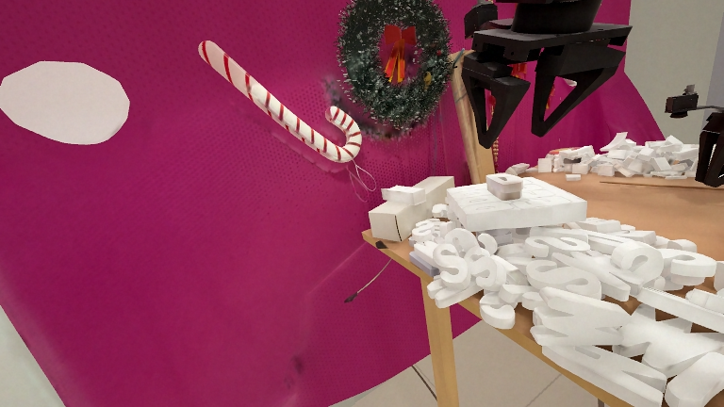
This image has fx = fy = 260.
Operator: Depth reading at the foam letter near column 618, row 381? Reply in plain English.
Robot: The camera is 183 millimetres from the foam letter near column 618, row 381.
Operator: When you look at this photo, can you tell me which of the two, the green tinsel wreath near column 358, row 58 or the large white foam slab near column 471, row 198, is positioned farther away from the camera that took it? Reply in plain English.
Robot: I'd go with the green tinsel wreath.
Operator: closer one? the surface at column 592, row 277 / the surface at column 713, row 171
Reply in plain English.
Robot: Pretty sure it's the surface at column 592, row 277.
Operator: Find which of the surface at column 675, row 277 and the surface at column 580, row 3 lies farther from the camera. Reply in plain English.
Robot: The farther one is the surface at column 675, row 277.
